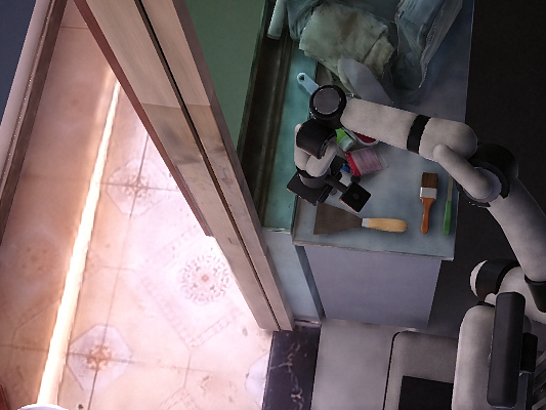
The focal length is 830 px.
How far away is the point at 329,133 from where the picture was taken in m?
1.397

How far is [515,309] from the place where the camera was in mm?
1276

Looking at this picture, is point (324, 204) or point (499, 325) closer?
point (499, 325)

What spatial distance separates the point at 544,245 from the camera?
131.0cm

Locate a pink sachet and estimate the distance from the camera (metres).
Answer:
(355, 158), 1.818 metres

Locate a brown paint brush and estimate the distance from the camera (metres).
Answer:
[429,196], 1.769 metres

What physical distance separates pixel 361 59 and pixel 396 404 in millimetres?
1030

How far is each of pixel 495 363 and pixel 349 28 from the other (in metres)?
0.852

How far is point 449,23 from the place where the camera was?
1877 mm

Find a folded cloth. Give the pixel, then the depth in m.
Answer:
[370, 40], 1.797 m

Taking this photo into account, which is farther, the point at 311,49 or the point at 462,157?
the point at 311,49

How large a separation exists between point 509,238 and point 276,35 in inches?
31.74

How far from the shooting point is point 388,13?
6.137 ft

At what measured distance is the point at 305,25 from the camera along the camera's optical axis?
1876 mm

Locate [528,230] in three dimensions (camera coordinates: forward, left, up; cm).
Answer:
(130.7, -40.5, -4.0)

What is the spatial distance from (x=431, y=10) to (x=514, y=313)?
2.243ft

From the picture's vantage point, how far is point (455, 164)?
1289 millimetres

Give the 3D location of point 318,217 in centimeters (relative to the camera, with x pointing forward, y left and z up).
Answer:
(179.0, -9.8, -2.8)

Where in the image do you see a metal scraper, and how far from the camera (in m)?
(336, 216), 1.784 m

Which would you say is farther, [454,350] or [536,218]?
[454,350]

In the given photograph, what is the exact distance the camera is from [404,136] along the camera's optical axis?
4.370 feet
